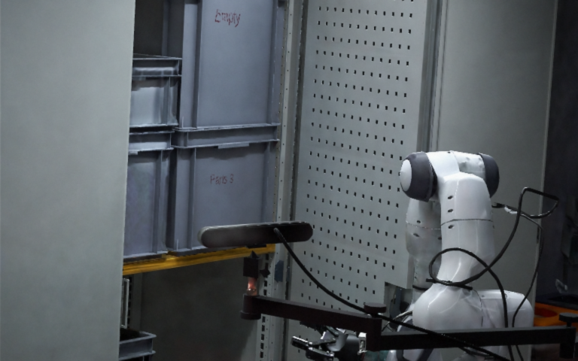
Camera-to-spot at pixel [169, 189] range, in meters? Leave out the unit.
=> 4.07
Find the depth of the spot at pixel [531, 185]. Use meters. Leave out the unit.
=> 5.29
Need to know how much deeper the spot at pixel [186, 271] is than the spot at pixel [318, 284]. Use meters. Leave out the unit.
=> 2.26
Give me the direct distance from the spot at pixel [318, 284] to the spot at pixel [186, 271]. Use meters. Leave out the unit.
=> 2.29
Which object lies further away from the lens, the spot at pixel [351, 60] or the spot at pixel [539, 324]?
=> spot at pixel [539, 324]
